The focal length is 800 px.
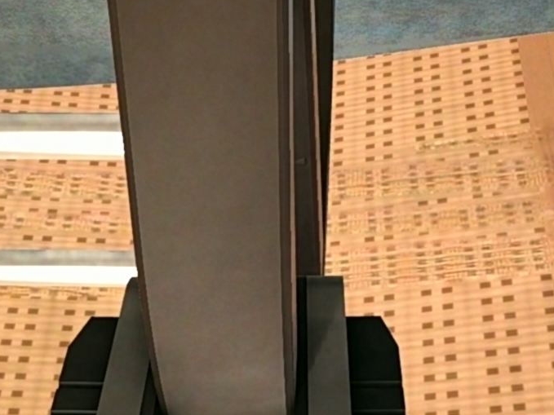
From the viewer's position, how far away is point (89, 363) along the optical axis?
105mm

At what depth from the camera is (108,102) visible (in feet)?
3.544

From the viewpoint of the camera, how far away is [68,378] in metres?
0.104

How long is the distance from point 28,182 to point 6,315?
0.181 m

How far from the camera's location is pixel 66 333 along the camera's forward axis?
888mm

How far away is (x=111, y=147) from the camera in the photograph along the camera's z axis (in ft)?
0.541

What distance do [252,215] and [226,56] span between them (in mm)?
16

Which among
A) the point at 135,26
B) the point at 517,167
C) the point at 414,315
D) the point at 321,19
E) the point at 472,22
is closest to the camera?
the point at 135,26

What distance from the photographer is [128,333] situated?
0.339 feet

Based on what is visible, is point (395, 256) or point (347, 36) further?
point (395, 256)

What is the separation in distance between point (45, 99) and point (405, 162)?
48.7 cm

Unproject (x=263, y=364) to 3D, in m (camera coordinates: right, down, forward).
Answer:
(-0.002, 0.018, 0.090)

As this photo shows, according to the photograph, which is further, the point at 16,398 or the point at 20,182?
the point at 20,182

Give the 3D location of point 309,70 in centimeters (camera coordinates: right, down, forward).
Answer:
(0.6, -2.4, 14.2)

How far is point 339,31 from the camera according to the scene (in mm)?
651

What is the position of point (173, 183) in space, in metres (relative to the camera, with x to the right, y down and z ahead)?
(-0.010, -0.002, 0.081)

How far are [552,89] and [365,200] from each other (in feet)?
0.858

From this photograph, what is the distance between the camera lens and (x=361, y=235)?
91.3 cm

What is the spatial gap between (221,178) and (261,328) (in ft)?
0.058

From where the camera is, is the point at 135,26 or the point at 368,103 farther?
the point at 368,103

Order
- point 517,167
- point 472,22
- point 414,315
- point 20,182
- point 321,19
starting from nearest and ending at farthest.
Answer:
1. point 321,19
2. point 472,22
3. point 414,315
4. point 517,167
5. point 20,182

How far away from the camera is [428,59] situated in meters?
1.032

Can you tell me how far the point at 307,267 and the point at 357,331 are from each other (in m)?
0.095
